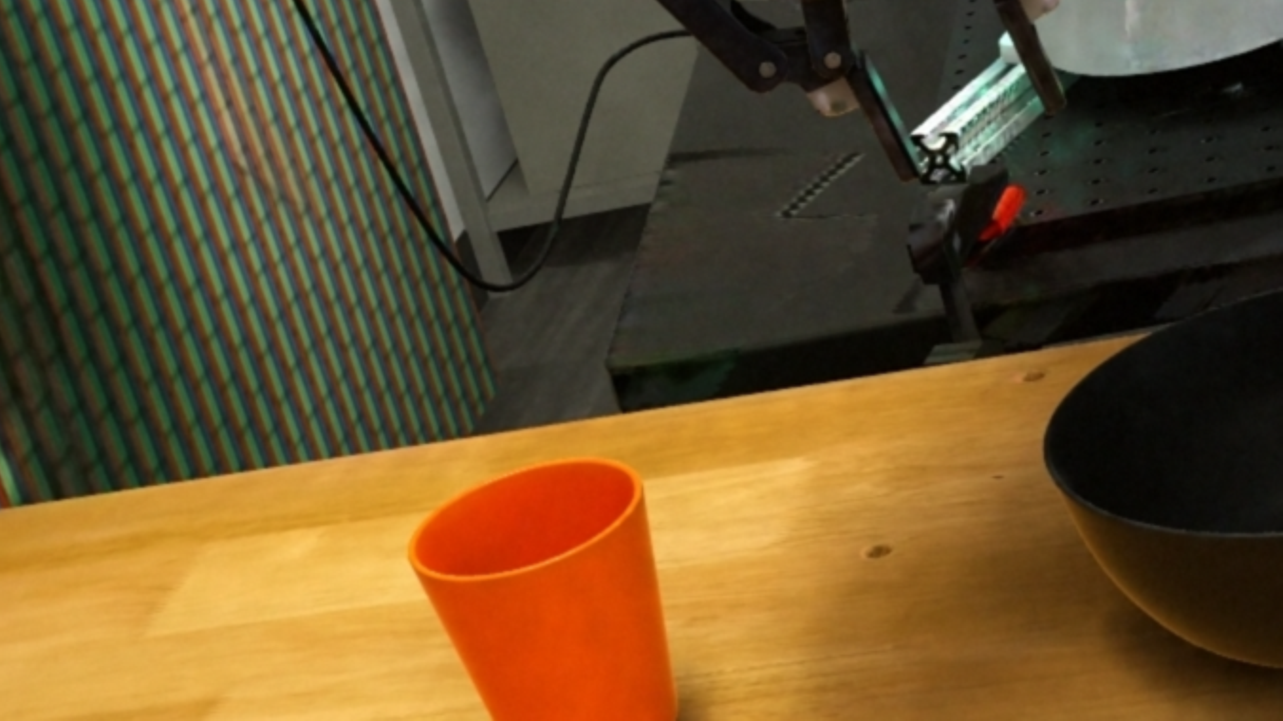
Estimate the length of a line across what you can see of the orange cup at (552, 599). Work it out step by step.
True size ~ 7.0 cm
Opposite edges: (440, 618), (658, 583)
Apparent size = sqrt((658 - 440)**2 + (618 - 583)**2) = 221 px
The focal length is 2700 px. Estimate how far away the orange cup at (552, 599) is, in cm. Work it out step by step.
Distance = focal length * true size / apparent size = 2700 * 7.0 / 221 = 85.5 cm
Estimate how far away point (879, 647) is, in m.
0.886
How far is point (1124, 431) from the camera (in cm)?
87.8
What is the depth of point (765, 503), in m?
1.012
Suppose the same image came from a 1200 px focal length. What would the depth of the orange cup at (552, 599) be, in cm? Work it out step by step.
Distance = focal length * true size / apparent size = 1200 * 7.0 / 221 = 38.0 cm
